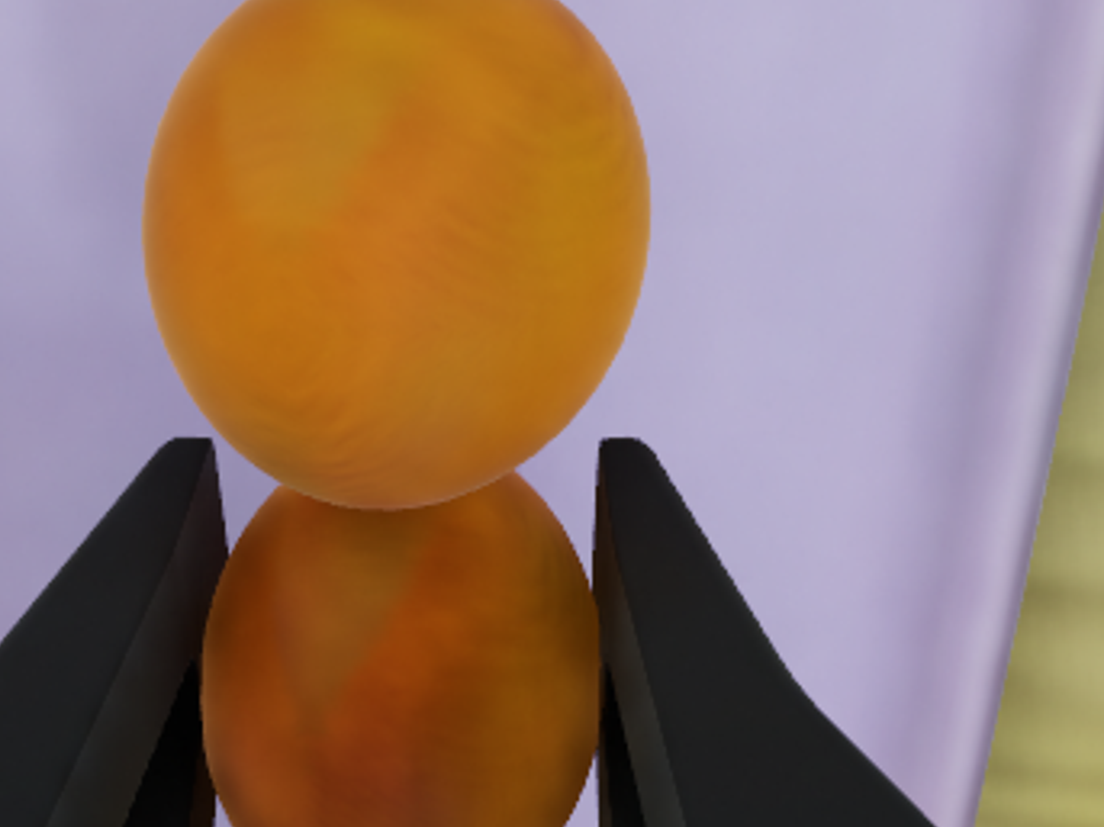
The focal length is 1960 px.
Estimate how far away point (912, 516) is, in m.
0.18
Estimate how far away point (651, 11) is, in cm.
16.5
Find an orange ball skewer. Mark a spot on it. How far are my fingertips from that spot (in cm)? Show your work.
Where the fingertips would meet: pixel (408, 501), depth ~ 13.5 cm
Orange ball skewer: pixel (329, 249), depth ~ 9.9 cm
Ahead = object depth - fingertip depth = 9.9 - 13.5 = -3.6 cm
Right of the fingertips ~ -0.3 cm
Down from the fingertips ~ -1.6 cm
Distance = sqrt(ahead**2 + right**2 + down**2) = sqrt((-3.6)**2 + (-0.3)**2 + (-1.6)**2) = 4.0 cm
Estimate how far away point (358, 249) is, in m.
0.10
